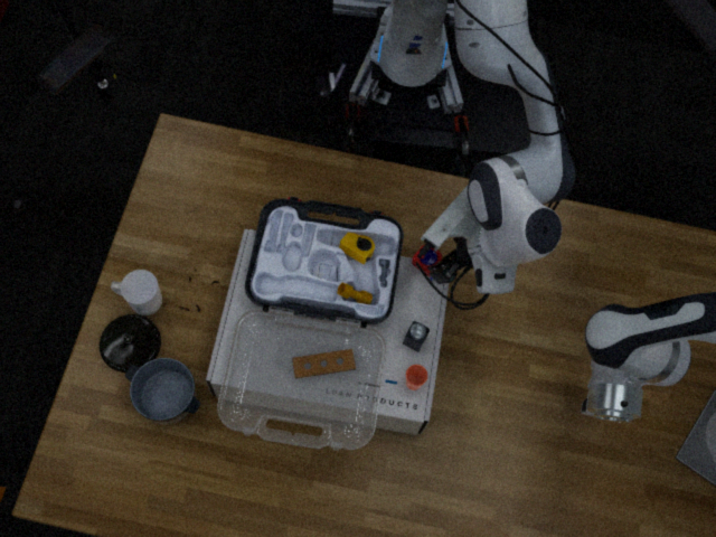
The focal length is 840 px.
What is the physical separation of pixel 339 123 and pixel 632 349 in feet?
2.952

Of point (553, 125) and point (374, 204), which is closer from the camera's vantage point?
point (553, 125)

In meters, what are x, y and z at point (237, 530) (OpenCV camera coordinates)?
(-0.225, 0.491, 1.565)

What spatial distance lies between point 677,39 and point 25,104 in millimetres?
2269

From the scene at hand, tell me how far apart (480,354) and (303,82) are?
29.52 inches

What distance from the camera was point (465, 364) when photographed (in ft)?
5.621

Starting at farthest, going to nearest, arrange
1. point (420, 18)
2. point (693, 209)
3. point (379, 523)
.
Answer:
point (693, 209)
point (420, 18)
point (379, 523)

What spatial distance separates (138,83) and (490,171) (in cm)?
181.7

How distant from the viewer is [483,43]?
4.039 ft

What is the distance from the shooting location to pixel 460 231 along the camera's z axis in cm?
144.3

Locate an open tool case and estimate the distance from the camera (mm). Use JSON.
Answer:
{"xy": [305, 280], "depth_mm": 1603}

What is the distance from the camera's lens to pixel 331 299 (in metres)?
1.596

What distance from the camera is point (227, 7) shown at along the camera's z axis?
2.945 m

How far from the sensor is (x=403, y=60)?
1832 millimetres

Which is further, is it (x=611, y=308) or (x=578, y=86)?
(x=578, y=86)

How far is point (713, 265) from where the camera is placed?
182.9 cm

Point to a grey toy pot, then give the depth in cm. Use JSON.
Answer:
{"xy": [151, 387], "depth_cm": 165.9}

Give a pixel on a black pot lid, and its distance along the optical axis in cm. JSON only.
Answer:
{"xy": [131, 349], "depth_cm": 167.4}

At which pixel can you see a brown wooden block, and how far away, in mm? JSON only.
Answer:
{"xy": [302, 360], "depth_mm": 1563}

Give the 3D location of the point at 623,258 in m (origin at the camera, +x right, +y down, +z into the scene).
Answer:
(0.580, -0.021, 1.824)

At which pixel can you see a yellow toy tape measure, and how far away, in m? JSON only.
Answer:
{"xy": [357, 244], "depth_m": 1.633}

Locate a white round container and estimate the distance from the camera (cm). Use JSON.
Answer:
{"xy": [137, 284], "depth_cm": 165.7}

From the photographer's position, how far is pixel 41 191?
8.629 feet
